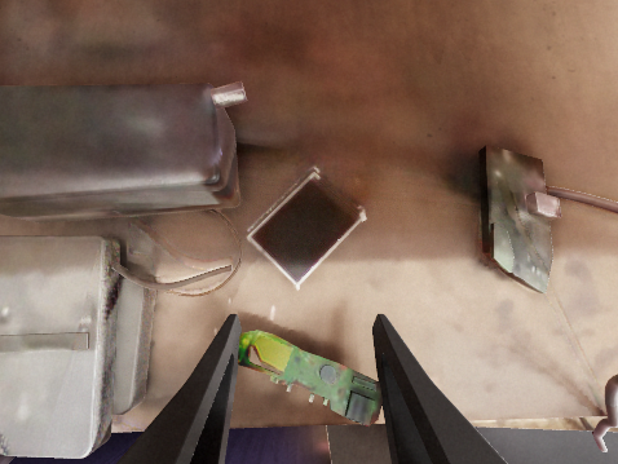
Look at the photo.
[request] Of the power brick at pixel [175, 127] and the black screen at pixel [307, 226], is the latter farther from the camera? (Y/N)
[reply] Y
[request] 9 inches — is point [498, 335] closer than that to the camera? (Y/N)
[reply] Y
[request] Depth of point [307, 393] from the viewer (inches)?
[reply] 6
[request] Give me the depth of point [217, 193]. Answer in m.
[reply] 0.13
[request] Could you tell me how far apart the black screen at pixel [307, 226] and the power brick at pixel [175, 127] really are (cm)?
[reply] 9
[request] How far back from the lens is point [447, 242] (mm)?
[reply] 159
